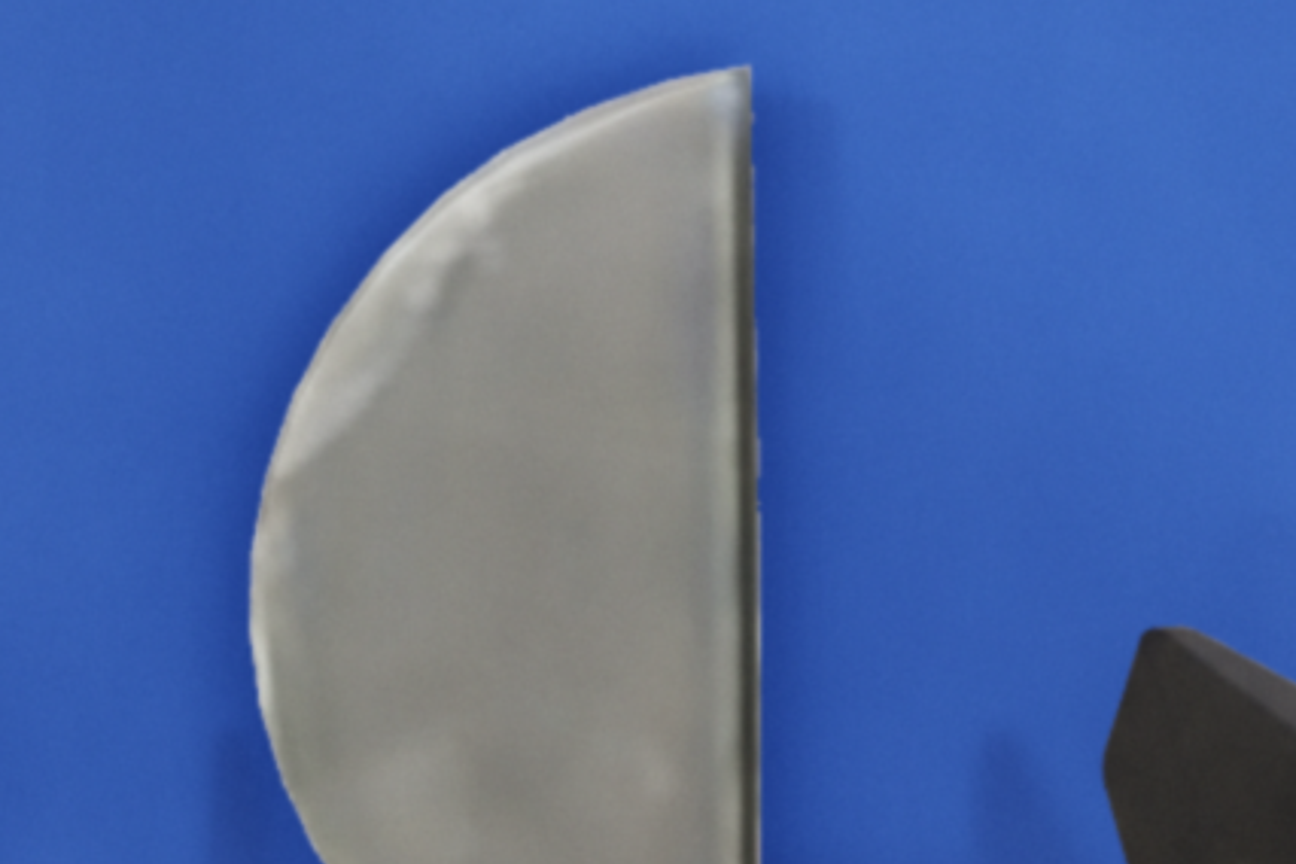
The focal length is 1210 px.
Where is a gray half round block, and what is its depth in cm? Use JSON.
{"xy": [485, 378], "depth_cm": 11.3}
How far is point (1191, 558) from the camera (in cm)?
14.1
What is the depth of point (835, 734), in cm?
14.0
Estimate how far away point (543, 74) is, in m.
0.131
